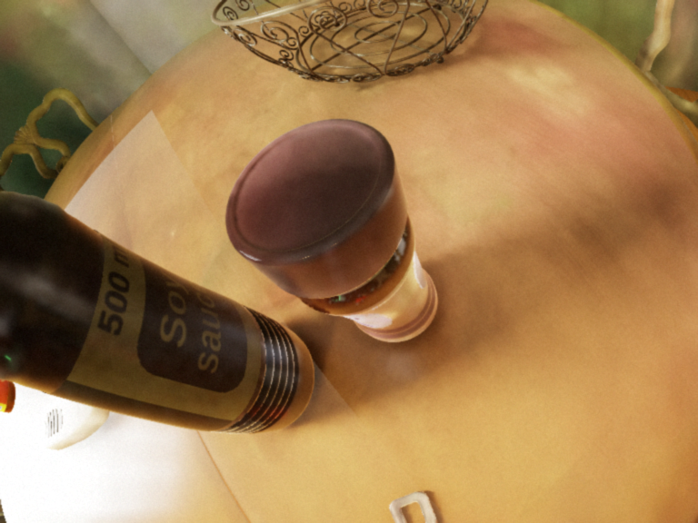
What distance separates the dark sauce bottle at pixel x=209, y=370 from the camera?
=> 105 mm.
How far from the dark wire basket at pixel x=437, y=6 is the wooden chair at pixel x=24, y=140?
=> 1318 mm.
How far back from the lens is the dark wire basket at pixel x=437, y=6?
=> 317 mm.
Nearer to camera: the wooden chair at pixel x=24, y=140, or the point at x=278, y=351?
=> The point at x=278, y=351.
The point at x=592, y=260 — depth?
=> 156 mm.
